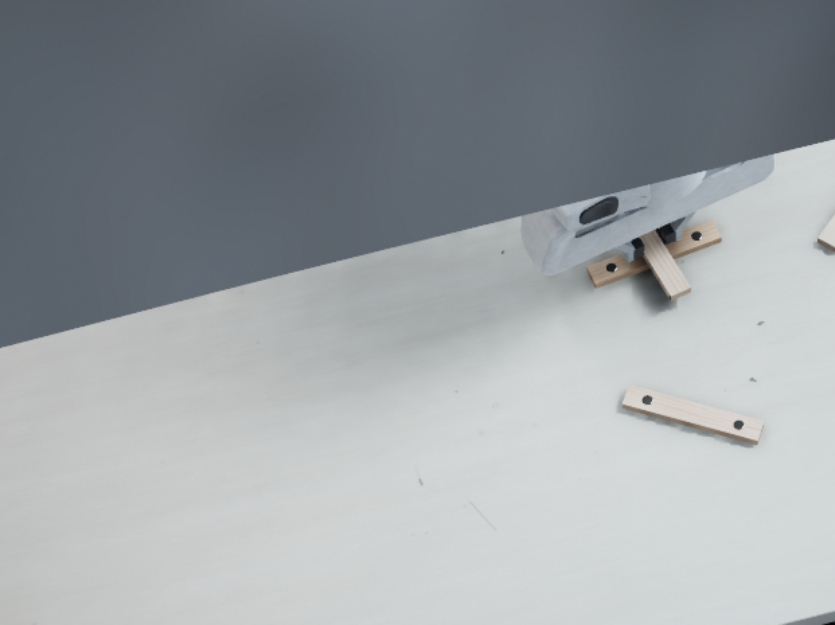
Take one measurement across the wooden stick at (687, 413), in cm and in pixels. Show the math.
True span ≈ 10.6 cm
Edge pixels: (625, 396), (760, 433)
Span in pixels = √((760 - 625)² + (433 - 396)²) = 140 px
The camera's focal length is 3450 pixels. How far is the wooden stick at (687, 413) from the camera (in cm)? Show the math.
Depth = focal length × true span / span in pixels = 3450 × 10.6 / 140 = 261.2 cm
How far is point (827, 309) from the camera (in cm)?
263.0
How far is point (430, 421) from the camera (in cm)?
259.8
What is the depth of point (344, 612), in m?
2.517
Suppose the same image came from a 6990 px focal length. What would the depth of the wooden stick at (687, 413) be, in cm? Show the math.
Depth = focal length × true span / span in pixels = 6990 × 10.6 / 140 = 529.2 cm
